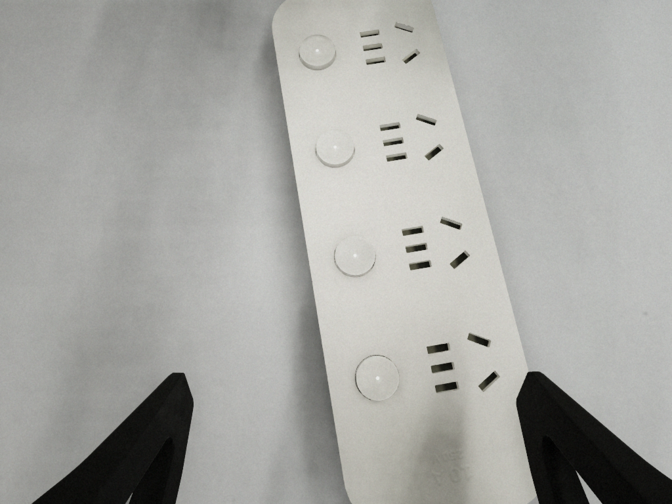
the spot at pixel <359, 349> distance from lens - 5.7 inches
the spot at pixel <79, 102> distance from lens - 7.9 inches
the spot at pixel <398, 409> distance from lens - 5.5 inches
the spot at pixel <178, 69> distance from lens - 8.0 inches
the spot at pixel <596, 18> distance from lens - 8.2 inches
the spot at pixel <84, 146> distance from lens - 7.7 inches
